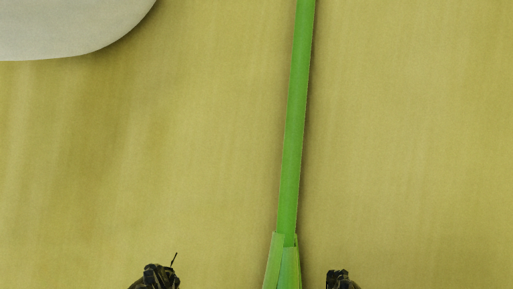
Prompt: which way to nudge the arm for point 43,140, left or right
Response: Left.

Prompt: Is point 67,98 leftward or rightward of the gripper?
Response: Left.

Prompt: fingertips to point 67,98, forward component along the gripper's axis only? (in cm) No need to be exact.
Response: 9 centimetres.

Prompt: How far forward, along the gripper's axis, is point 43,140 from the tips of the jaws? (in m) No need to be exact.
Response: 0.09 metres.

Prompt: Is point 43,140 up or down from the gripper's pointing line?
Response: Down.

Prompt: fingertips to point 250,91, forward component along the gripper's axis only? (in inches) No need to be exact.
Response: 3 inches.

